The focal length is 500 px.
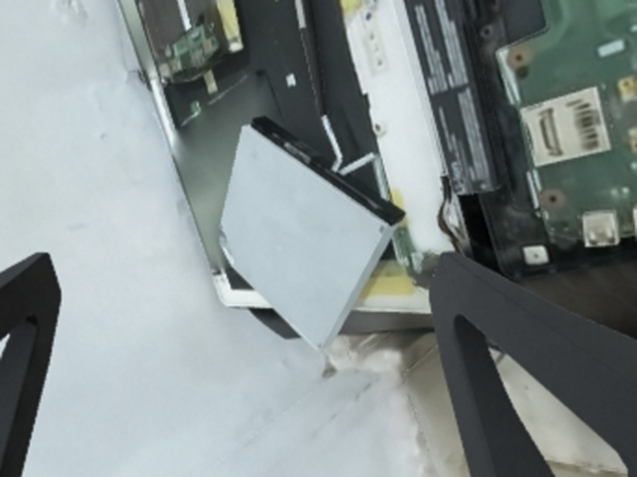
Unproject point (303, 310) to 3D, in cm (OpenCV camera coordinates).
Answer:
(-1.4, 5.2, 36.2)

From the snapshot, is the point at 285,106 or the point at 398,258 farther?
the point at 285,106

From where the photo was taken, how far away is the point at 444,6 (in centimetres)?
24.3

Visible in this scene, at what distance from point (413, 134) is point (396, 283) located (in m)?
0.091

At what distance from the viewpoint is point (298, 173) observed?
323 mm

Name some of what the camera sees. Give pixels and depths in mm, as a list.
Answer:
- light grey optical drive (285, 225): 346 mm

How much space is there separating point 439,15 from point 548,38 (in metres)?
0.047

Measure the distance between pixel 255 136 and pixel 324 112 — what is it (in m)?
0.054

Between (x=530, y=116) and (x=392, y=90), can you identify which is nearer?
(x=530, y=116)

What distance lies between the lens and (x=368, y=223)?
0.301 meters

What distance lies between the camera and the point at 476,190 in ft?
0.861

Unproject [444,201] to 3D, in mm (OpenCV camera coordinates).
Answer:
(61, -19, 275)

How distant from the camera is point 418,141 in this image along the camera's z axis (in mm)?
283

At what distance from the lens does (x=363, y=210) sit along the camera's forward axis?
11.84 inches

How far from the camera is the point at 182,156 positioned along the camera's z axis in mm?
421

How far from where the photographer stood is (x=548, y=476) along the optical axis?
0.330 feet

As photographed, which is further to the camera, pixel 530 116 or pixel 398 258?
pixel 398 258

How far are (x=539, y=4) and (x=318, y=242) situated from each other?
0.550 feet
